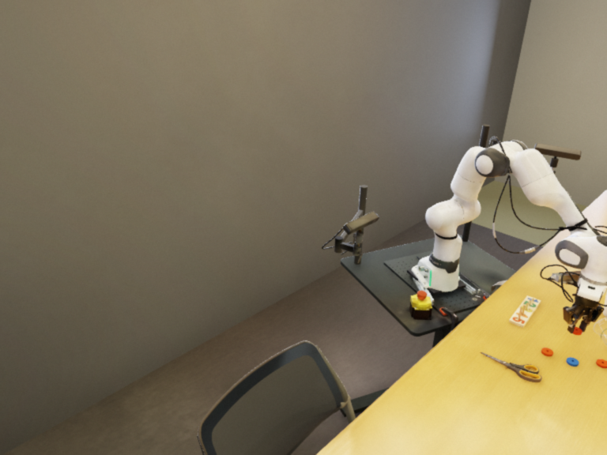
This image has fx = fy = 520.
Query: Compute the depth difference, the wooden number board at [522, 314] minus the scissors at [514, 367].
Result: 0.26 meters.
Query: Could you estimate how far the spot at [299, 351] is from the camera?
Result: 1.43 meters.
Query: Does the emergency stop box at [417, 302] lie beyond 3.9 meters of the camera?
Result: No.
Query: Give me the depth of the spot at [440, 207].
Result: 2.02 meters.
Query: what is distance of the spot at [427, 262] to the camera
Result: 2.22 meters.
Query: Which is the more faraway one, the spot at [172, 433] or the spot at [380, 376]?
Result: The spot at [380, 376].
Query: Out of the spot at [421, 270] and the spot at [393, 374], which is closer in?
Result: The spot at [421, 270].
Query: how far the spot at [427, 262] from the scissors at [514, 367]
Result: 0.64 meters.
